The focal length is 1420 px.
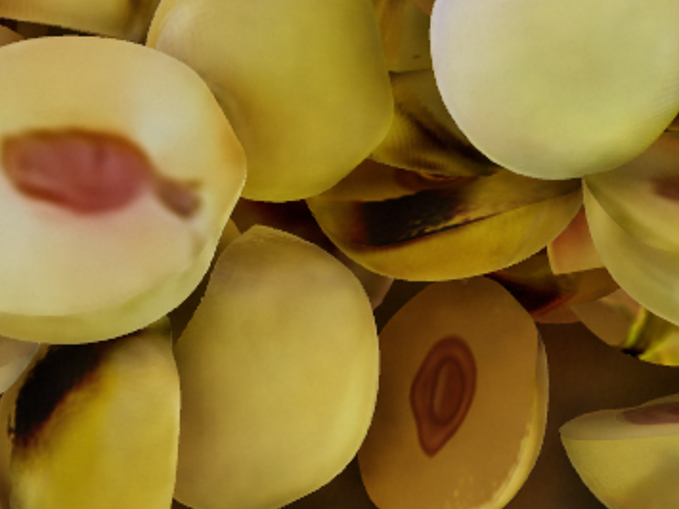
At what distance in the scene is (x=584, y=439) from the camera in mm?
330

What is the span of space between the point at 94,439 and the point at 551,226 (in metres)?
0.116

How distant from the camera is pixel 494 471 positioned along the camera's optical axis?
13.25 inches

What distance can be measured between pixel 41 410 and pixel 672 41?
0.157 m

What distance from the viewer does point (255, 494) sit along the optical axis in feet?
1.100

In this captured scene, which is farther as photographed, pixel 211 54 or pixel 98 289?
pixel 211 54

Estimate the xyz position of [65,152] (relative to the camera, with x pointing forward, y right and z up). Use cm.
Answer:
(30.8, -5.8, 2.2)

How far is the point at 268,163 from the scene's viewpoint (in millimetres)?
330

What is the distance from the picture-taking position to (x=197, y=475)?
33.2cm

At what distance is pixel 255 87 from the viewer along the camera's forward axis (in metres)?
0.319

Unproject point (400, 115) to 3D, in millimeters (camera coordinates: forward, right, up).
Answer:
(349, 15, 34)

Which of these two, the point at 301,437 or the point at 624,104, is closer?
the point at 624,104

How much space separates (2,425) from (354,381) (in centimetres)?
7.9

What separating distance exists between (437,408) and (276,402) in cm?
5.0

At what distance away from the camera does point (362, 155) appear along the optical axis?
0.345m

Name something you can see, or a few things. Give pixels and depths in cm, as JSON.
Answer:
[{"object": "yellow peach", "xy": [280, 366], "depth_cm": 32.0}]

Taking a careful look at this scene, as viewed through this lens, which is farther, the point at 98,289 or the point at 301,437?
the point at 301,437

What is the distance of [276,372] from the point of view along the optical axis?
12.61 inches
